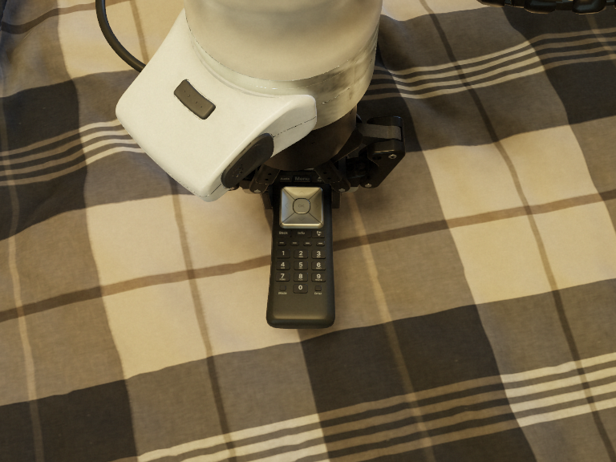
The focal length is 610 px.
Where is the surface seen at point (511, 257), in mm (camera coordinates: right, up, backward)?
(175, -22, -527)

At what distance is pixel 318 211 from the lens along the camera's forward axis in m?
0.467

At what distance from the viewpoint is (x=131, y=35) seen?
62.3 cm

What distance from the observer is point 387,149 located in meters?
0.385

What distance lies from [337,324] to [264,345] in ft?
0.207

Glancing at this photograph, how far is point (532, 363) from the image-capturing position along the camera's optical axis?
0.507 metres

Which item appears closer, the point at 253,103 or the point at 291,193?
the point at 253,103

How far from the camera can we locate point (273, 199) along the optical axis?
475mm

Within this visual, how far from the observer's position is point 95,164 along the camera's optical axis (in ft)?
1.892

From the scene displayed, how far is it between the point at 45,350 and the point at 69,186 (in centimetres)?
15.0

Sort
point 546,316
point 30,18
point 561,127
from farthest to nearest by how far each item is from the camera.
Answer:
1. point 30,18
2. point 561,127
3. point 546,316

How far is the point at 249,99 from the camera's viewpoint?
0.883 feet

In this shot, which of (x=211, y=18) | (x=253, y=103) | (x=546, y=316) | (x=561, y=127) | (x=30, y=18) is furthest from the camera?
(x=30, y=18)

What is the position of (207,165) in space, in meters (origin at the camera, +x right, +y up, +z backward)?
(-0.044, 0.029, -0.270)

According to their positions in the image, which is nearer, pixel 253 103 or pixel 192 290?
pixel 253 103

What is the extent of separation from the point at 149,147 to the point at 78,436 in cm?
31.4

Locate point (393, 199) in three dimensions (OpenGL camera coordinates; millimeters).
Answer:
(76, 28, -548)

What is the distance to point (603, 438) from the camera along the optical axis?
0.490 meters

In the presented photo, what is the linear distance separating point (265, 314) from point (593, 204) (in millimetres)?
307

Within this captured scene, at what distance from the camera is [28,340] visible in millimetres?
520

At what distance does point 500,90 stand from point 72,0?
44.0 cm

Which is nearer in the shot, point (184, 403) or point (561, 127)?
point (184, 403)

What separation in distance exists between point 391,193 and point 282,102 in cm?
29.7
